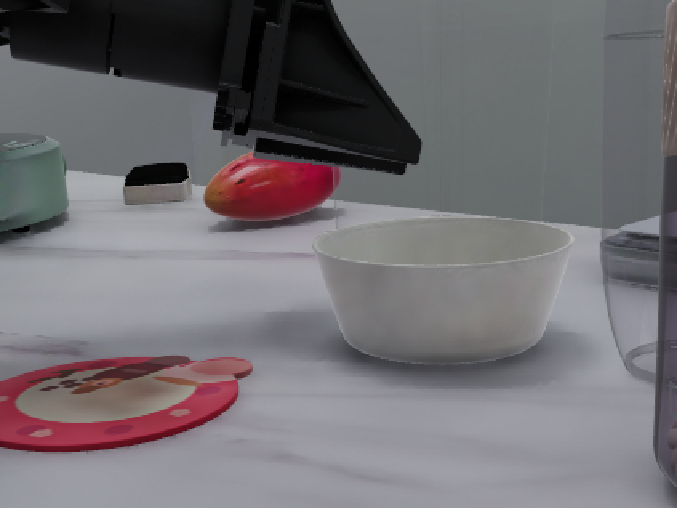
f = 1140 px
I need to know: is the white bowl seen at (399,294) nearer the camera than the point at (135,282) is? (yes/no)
yes
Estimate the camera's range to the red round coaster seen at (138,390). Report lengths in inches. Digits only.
18.5
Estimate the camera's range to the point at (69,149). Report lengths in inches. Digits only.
82.1
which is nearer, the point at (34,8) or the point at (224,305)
point at (34,8)
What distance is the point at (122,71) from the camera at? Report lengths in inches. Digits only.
22.0
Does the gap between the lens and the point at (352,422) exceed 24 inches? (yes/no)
no
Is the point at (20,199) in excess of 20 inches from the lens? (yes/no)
yes
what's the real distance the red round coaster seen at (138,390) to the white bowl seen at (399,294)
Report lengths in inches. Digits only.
4.6
